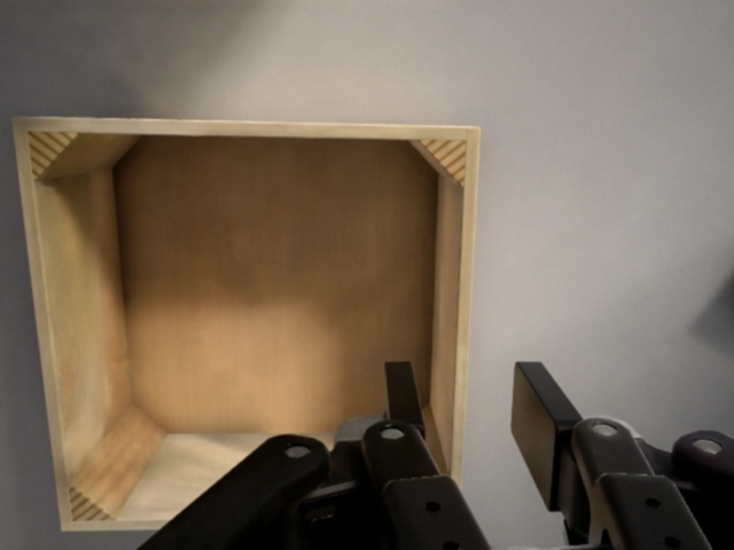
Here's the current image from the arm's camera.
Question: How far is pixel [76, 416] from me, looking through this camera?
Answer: 20.9 cm.

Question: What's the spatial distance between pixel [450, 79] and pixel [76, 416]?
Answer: 17.6 cm.

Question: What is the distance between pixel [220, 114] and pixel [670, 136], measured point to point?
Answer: 17.4 cm.

